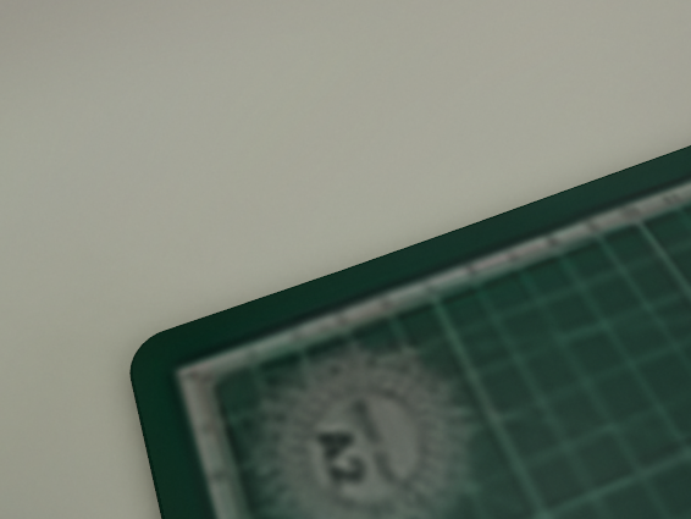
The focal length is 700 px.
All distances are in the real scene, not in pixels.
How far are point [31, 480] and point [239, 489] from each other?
Roughly 1.7 inches.
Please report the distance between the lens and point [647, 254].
Roughly 5.9 inches.
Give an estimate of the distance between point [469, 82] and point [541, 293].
Roughly 2.7 inches.
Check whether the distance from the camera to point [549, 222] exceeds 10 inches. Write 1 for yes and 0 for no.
0
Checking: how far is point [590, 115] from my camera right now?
Roughly 7.0 inches.
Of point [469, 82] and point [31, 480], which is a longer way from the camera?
Point [469, 82].
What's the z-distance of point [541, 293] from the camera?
Roughly 5.8 inches.
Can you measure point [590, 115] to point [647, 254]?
Roughly 1.8 inches.
